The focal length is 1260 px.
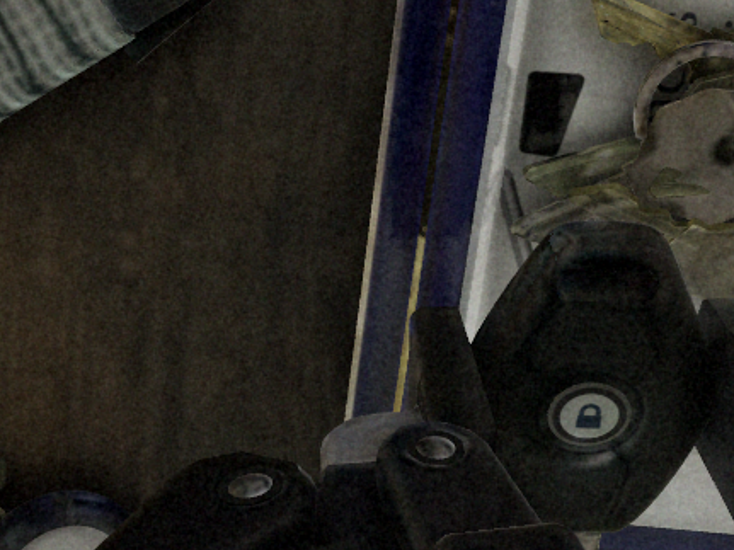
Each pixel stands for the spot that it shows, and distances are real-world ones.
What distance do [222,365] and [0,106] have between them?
72 millimetres

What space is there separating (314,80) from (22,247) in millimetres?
66

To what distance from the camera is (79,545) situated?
25.8 centimetres

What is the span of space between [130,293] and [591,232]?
12.3 centimetres

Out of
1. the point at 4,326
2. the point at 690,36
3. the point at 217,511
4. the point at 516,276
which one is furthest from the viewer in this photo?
the point at 4,326

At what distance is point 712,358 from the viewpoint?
0.164 metres

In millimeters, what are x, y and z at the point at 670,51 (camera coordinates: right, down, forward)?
(55, -41, 231)

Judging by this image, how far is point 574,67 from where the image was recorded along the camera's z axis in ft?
0.767

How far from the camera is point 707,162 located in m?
0.231

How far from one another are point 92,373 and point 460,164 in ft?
0.299

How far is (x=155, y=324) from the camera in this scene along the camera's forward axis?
0.834ft

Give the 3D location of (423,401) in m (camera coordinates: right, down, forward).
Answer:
(0.006, 0.015, 0.146)

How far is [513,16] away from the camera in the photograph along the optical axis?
0.691 ft

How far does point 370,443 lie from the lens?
5.43 inches

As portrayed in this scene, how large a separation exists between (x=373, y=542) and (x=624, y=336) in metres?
0.051

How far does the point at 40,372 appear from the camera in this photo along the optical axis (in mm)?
257

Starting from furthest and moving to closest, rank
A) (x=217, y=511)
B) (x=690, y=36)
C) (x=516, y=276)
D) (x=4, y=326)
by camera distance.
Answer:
(x=4, y=326) → (x=690, y=36) → (x=516, y=276) → (x=217, y=511)

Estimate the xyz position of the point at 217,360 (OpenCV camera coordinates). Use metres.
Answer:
(-0.031, 0.017, 0.258)

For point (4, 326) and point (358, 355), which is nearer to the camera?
point (358, 355)

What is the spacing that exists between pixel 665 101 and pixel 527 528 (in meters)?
0.151

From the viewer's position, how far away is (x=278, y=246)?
249mm

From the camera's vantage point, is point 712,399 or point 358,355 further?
point 358,355
